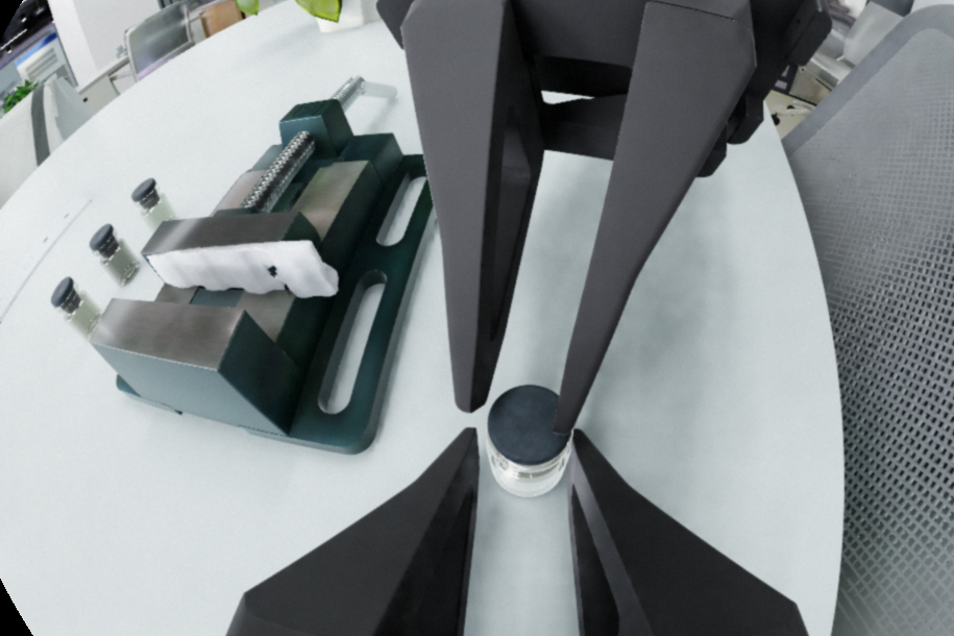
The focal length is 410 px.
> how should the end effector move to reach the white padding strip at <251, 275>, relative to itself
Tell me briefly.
0.088 m left, 0.042 m up and 0.024 m forward to reach the white padding strip at <251, 275>.
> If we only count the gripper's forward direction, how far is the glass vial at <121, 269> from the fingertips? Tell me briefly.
I'd say 0.063 m.
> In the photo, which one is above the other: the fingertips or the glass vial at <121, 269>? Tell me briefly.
The glass vial at <121, 269> appears above the fingertips in the photo.
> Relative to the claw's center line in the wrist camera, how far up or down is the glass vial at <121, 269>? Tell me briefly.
Around 0.037 m up, I think.
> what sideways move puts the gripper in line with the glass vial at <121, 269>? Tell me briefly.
Best guess: 0.228 m left.
